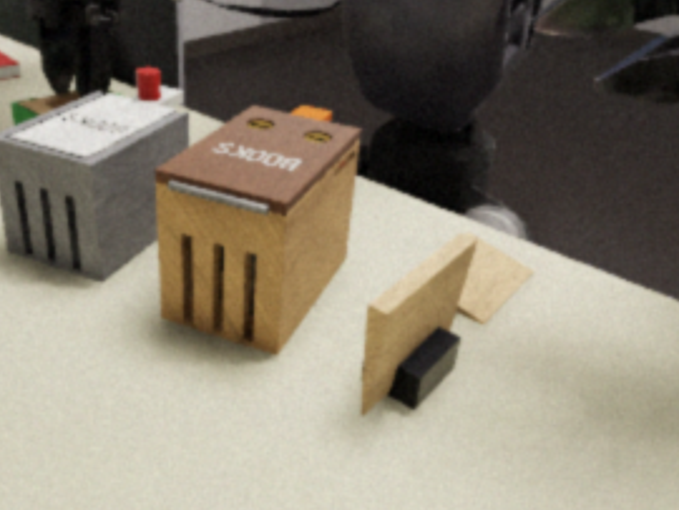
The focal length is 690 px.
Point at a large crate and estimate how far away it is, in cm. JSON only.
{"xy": [280, 197], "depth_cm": 34.1}
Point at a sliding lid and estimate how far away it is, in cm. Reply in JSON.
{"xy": [86, 131], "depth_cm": 43.1}
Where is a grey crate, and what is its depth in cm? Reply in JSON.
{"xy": [38, 217], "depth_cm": 42.6}
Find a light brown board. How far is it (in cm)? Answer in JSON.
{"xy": [401, 302], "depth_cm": 31.9}
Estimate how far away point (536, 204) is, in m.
2.333
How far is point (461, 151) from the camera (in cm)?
77.9
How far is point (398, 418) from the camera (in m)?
0.350
